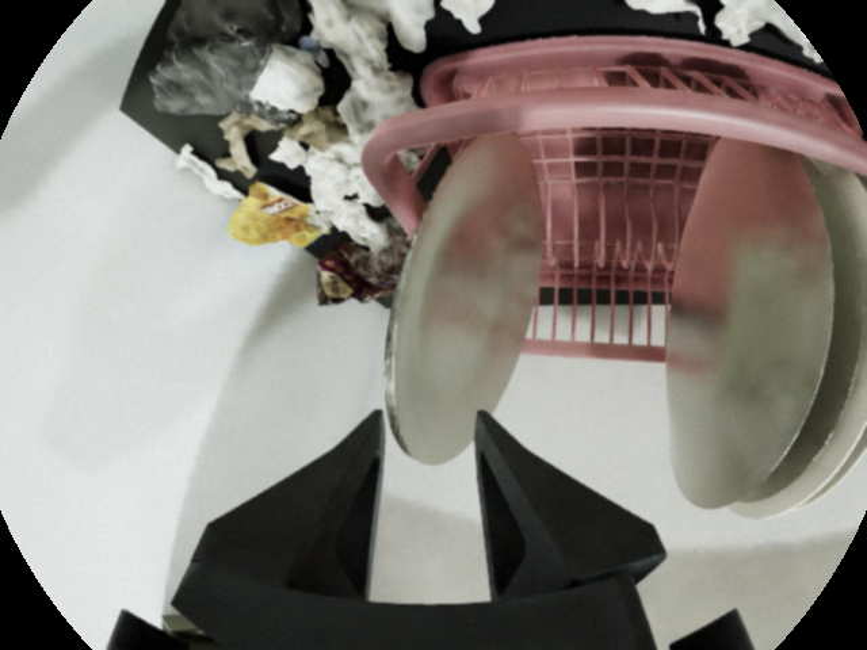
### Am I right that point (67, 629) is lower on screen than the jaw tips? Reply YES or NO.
YES

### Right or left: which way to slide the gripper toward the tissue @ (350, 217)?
left

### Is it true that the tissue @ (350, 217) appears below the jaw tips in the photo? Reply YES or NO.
NO

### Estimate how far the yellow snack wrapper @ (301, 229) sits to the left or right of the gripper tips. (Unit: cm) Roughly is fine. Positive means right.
-15

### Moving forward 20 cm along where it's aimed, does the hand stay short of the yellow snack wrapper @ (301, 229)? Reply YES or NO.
YES

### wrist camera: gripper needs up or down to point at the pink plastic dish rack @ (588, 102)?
up

